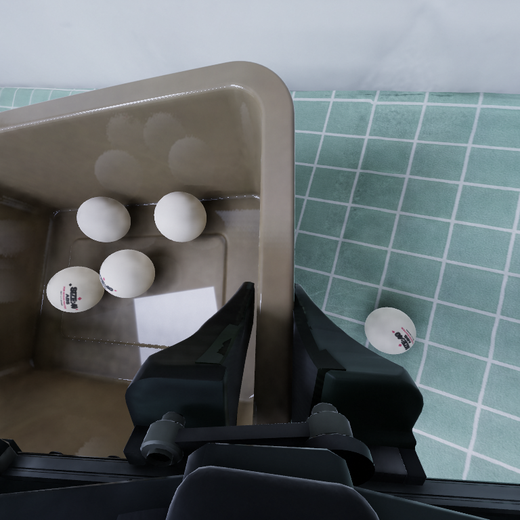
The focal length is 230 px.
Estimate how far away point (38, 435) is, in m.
0.152
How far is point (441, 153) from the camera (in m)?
0.236
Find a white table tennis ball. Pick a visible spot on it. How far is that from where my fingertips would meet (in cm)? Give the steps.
Where the fingertips would meet: at (273, 297), depth ≈ 12.0 cm
White table tennis ball: at (391, 338), depth ≈ 19.0 cm
Ahead = object depth − fingertip depth = 19.0 − 12.0 = 7.0 cm
Right of the fingertips ≈ 10.1 cm
Down from the fingertips ≈ 4.5 cm
Straight-line distance = √(ahead² + right² + down²) = √(7.0² + 10.1² + 4.5²) = 13.1 cm
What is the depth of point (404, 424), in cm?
5.5
